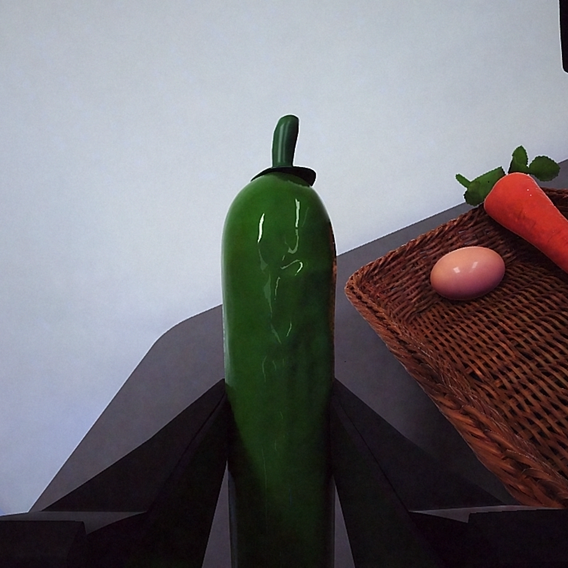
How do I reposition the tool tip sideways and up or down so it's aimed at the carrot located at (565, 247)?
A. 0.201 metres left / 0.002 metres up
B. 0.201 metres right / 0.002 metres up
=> B
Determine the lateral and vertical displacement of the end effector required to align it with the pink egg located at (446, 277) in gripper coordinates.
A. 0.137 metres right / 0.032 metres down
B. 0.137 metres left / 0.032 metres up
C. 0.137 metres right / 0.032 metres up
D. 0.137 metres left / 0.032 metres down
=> A
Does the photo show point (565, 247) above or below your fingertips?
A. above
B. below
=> A
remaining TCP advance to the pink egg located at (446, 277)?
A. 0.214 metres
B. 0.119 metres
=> A
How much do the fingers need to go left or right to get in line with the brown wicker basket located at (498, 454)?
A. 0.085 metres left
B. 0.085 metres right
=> B
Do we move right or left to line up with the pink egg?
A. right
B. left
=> A
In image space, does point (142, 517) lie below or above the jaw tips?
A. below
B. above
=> A
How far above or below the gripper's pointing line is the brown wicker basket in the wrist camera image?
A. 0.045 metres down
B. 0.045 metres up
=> A
